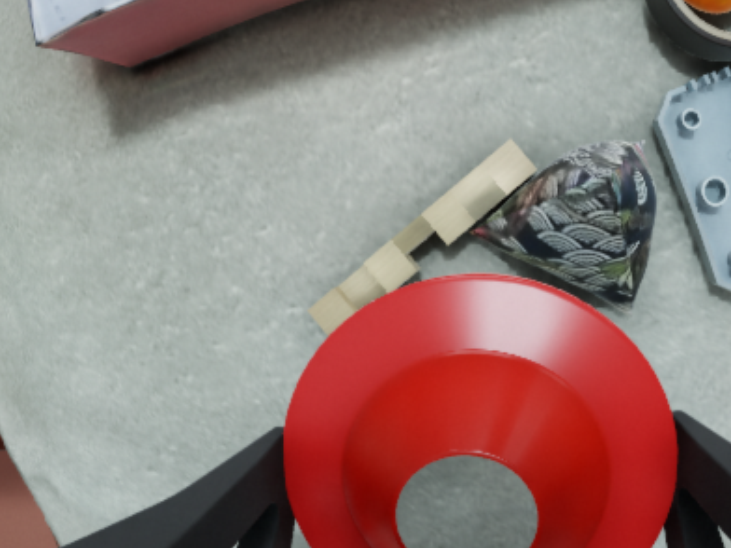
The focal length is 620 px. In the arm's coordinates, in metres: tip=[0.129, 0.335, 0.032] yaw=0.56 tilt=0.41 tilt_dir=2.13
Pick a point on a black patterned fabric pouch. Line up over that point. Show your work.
Black patterned fabric pouch: at (592, 222)
Going straight down, the gripper lands at: (478, 361)
Gap right in the picture ≈ 0.029 m
Gap up in the picture ≈ 0.042 m
Picture right, in the arm's axes = (cos(yaw), sin(yaw)) = (cos(0.56), sin(0.56)) = (0.847, 0.531)
Picture up, in the arm's axes = (-sin(yaw), cos(yaw)) = (-0.531, 0.847)
Move = gap right · picture right + gap up · picture up = 0.029 · (0.847, 0.531) + 0.042 · (-0.531, 0.847) = (0.002, 0.051) m
Target = tip + move = (0.129, 0.335) + (0.002, 0.051) = (0.131, 0.386) m
Length of the move = √(0.002² + 0.051²) = 0.051 m
Lined up before the move (within 0.02 m)? 0.051 ≥ 0.02, so no
